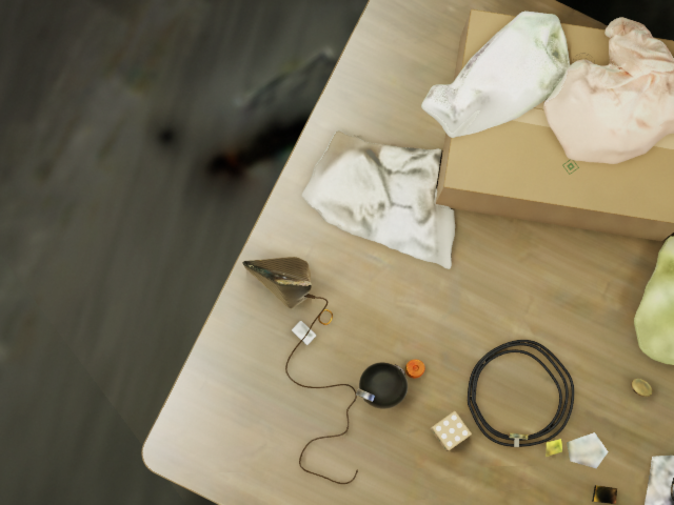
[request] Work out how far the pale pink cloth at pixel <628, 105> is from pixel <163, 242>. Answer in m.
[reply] 1.40 m
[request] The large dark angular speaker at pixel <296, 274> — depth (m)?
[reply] 4.47 m
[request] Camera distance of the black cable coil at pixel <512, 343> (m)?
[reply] 4.59 m
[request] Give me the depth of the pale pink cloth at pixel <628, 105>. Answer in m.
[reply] 4.33 m
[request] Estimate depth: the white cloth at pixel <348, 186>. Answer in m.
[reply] 4.59 m
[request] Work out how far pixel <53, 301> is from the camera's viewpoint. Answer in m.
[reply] 5.31 m
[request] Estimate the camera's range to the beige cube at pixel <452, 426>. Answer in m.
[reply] 4.52 m
